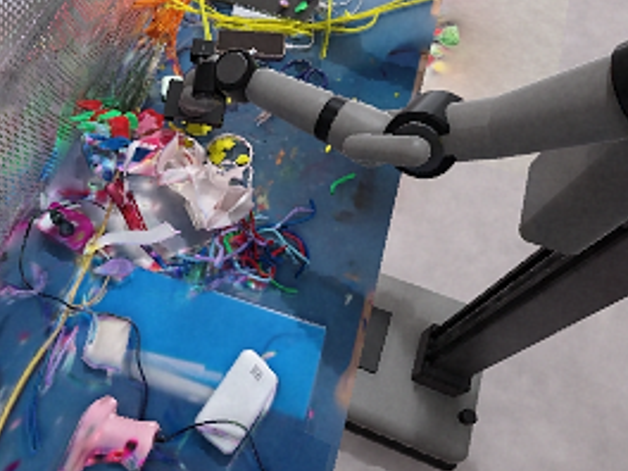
Q: How far is the spot at (572, 193) from me, looking through this camera in metres? Leave out the unit.
A: 0.813
Q: Please report the distance between the lens and the white power bank at (231, 391). I need it in metres. Leave out the unit.
A: 0.746
Q: Which is nearer to the camera, would you say: the spot at (610, 148) or the spot at (517, 348)?
A: spot at (610, 148)
Q: the spot at (603, 360) or the spot at (441, 139) nearer to camera
A: spot at (441, 139)
Q: Guess how far the spot at (576, 246) is from the lens. I need it in metres. Leave out the unit.
A: 0.890
